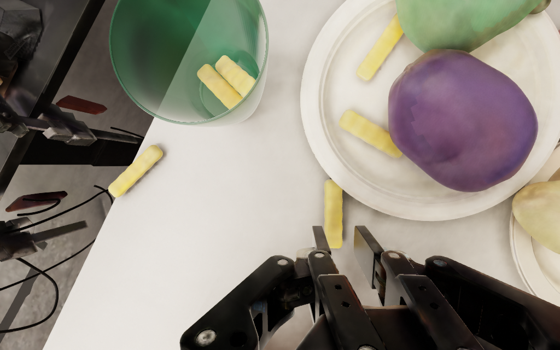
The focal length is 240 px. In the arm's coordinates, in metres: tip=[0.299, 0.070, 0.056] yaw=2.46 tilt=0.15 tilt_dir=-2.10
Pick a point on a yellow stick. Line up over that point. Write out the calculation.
Yellow stick: at (137, 167)
Where the gripper would land: (332, 230)
Error right in the picture ≈ -0.156 m
Error up in the picture ≈ 0.053 m
Picture right, in the arm's axes = (cos(yaw), sin(yaw)) = (cos(2.46), sin(2.46)) = (-0.777, 0.630)
Picture up, in the arm's axes = (-sin(yaw), cos(yaw)) = (-0.630, -0.777)
Move = error right × picture right + error up × picture up = -0.156 × (-0.777, 0.630) + 0.053 × (-0.630, -0.777) = (0.088, -0.139) m
New position = tip + move = (0.299, 0.070) + (0.088, -0.139) = (0.387, -0.069) m
Length of the move = √(0.088² + (-0.139)²) = 0.165 m
Lined up before moving (within 0.02 m)? 0.165 ≥ 0.02, so no
